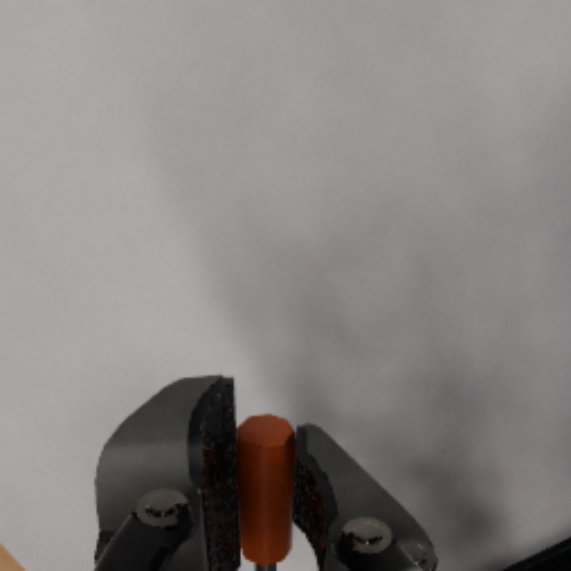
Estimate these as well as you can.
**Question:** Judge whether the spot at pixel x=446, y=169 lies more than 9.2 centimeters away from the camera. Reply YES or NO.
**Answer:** YES

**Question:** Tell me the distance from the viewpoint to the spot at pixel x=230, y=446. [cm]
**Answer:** 12.0 centimeters

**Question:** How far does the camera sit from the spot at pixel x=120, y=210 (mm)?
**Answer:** 167 millimeters

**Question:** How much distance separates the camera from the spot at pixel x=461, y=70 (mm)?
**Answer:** 155 millimeters

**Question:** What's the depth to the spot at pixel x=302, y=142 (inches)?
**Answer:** 6.4 inches

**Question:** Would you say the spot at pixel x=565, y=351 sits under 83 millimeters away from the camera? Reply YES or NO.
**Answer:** NO

